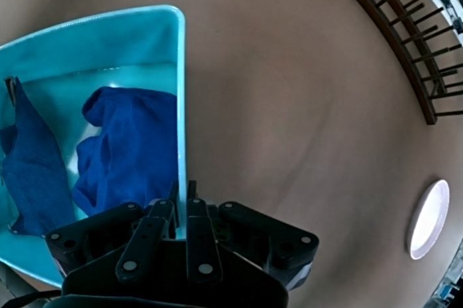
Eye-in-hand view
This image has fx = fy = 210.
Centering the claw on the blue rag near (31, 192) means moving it 196 mm to the left and 27 mm down.
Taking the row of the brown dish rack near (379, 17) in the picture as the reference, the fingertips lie below it.
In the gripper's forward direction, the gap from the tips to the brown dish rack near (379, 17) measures 83 mm.
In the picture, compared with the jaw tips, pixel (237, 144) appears higher.
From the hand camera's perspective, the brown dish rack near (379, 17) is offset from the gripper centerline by 232 mm up.
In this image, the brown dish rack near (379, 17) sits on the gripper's right.
